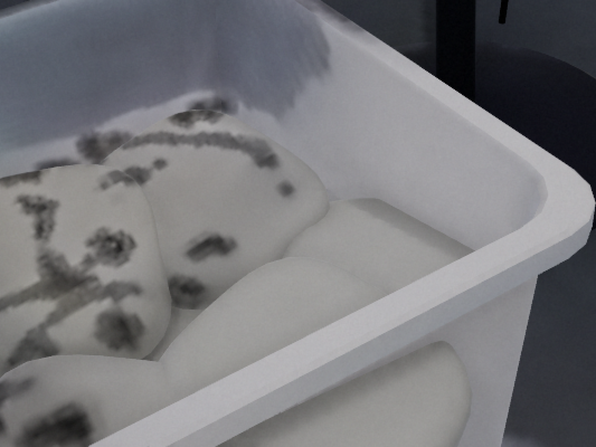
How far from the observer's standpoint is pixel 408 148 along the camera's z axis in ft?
1.590

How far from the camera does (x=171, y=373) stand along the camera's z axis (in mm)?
370

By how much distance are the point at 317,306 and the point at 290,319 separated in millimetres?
13

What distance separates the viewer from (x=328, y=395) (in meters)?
0.371

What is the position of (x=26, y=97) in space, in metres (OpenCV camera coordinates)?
(-0.156, -0.072, 0.575)

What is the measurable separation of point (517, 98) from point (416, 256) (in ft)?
1.905

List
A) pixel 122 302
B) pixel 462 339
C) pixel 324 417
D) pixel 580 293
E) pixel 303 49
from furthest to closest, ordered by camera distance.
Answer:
pixel 580 293
pixel 303 49
pixel 122 302
pixel 462 339
pixel 324 417

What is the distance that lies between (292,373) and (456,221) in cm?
16.0

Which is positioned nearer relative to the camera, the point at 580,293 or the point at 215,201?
the point at 215,201

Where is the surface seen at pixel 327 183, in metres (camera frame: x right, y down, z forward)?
(0.016, -0.022, 0.561)

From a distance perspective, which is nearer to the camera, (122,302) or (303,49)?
(122,302)

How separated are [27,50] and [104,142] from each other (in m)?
0.075

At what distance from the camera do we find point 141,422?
32.4 cm

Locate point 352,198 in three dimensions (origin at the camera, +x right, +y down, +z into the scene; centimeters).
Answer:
(3.0, -1.4, 54.1)

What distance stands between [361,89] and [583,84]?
591 mm

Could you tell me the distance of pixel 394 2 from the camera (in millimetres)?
1257

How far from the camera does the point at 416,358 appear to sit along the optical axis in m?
0.387

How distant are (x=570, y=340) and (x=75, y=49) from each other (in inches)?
17.86

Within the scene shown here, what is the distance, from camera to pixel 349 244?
1.546 feet

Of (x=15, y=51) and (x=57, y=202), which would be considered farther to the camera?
(x=15, y=51)

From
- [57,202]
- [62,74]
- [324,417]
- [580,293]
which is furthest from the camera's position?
[580,293]

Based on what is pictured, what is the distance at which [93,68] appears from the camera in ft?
1.933

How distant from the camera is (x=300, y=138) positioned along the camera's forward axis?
574 millimetres
